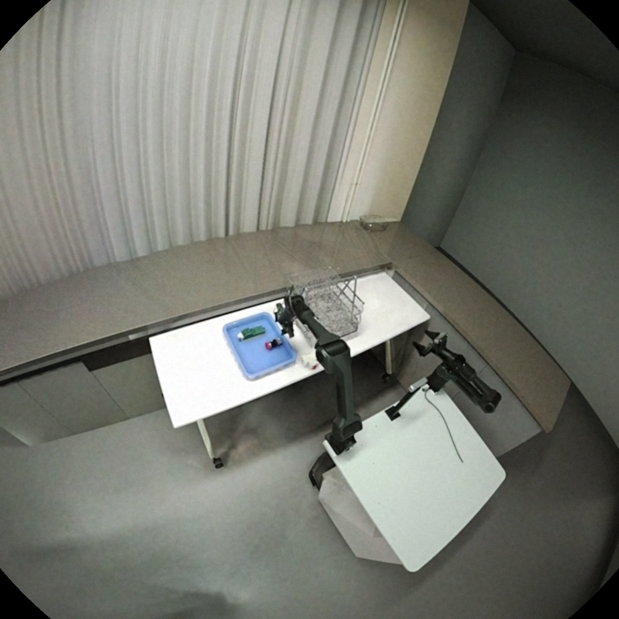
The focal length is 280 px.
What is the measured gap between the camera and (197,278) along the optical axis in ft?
4.568

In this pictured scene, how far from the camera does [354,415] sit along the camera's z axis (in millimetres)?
871

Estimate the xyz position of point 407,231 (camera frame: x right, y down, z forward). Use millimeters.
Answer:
(860, -678, 2263)

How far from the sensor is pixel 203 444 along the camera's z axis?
155.4 cm

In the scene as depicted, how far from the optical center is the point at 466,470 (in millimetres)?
959

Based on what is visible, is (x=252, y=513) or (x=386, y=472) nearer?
(x=386, y=472)

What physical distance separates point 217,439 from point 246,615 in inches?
46.03

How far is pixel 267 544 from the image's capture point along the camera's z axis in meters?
1.179

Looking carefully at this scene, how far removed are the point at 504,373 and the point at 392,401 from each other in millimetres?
950

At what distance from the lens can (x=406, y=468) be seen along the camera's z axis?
3.133ft

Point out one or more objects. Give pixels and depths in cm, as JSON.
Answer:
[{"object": "grey mesh rack", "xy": [335, 284], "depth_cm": 144.8}]

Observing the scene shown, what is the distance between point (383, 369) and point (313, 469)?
106.8 cm

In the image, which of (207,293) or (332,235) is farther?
(332,235)

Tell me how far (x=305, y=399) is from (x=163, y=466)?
43.36 inches

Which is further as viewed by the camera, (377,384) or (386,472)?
(377,384)

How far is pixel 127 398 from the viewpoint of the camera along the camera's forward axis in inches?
54.52

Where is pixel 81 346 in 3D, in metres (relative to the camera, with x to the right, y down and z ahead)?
(-1.044, 0.168, 0.970)

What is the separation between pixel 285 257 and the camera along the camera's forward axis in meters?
1.653
